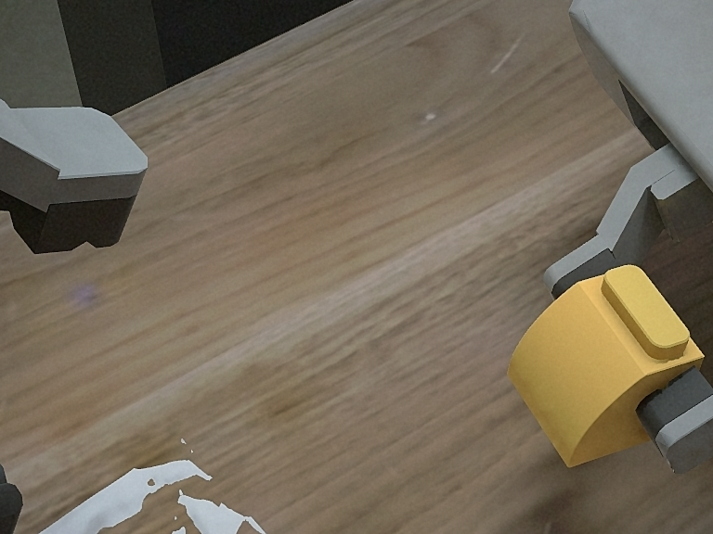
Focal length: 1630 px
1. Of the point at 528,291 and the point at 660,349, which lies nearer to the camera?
point at 660,349
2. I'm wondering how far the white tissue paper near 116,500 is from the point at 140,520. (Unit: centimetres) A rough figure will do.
1
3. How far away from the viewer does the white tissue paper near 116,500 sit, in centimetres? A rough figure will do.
45
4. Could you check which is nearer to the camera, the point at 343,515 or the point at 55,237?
point at 55,237
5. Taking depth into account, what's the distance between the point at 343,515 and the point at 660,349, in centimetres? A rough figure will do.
11
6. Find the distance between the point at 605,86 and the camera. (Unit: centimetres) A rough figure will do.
45
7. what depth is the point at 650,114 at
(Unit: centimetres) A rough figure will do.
42
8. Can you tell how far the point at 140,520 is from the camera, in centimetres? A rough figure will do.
45
